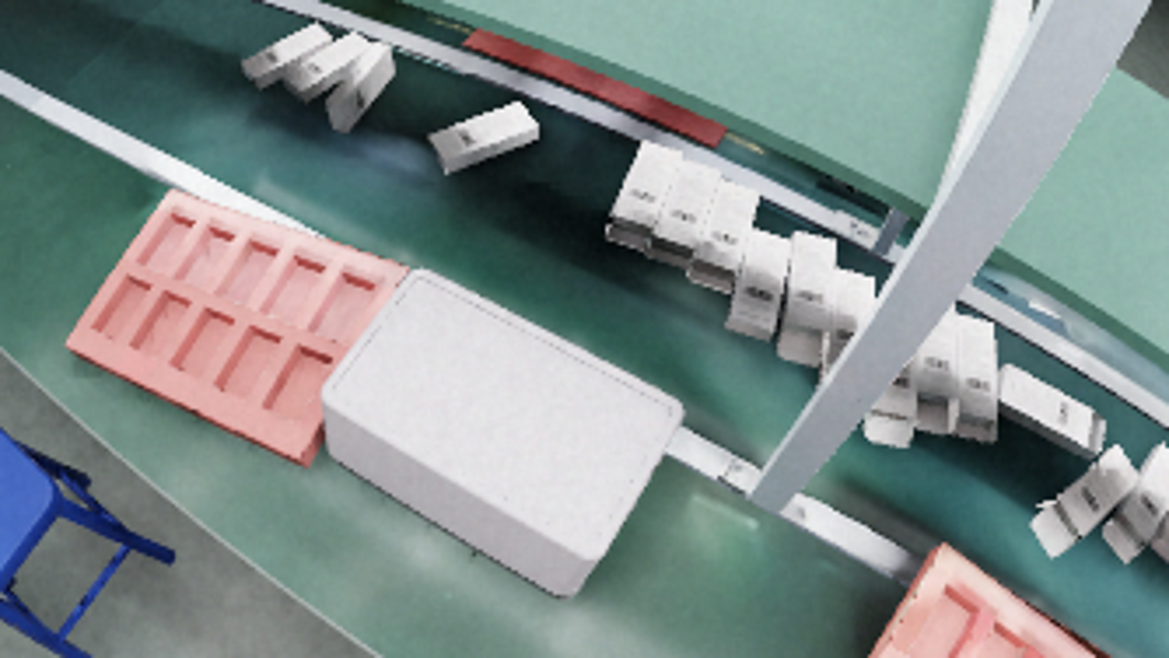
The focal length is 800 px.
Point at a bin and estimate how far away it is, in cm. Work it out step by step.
Position in the image: (488, 453)
Edge pixels: (354, 343), (633, 510)
Apparent span = sqrt((633 - 354)^2 + (510 - 343)^2) = 325 px
True span: about 36.1 cm
Distance from the camera = focal length * true span / apparent span = 800 * 36.1 / 325 = 88.9 cm
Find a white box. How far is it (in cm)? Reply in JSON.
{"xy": [764, 260], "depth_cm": 103.7}
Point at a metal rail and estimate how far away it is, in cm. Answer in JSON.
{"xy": [806, 208], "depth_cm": 110.1}
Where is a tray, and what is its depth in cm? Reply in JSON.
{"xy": [215, 344], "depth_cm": 103.1}
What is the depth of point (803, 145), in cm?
55.2
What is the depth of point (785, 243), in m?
1.049
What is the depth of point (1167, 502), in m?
0.824
